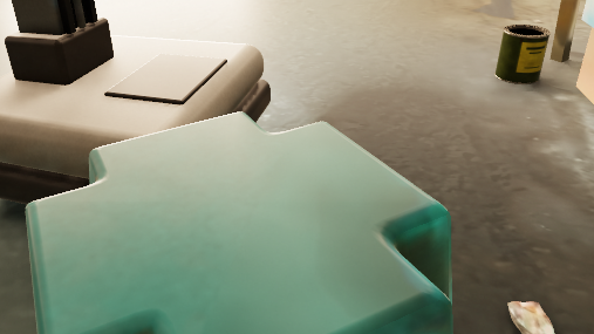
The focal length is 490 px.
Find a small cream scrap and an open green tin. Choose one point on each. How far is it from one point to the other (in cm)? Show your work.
Small cream scrap: pixel (537, 318), depth ≈ 60.8 cm
Open green tin: pixel (525, 47), depth ≈ 118.6 cm
Offset across the image ≈ 53.1 cm
Depth offset = 118.6 − 60.8 = 57.8 cm
Straight-line distance = √(offset across the image² + depth offset²) = √(53.1² + 57.8²) = 78.5 cm
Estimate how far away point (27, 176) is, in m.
0.788
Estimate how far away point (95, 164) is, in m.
0.401
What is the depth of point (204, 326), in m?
0.247
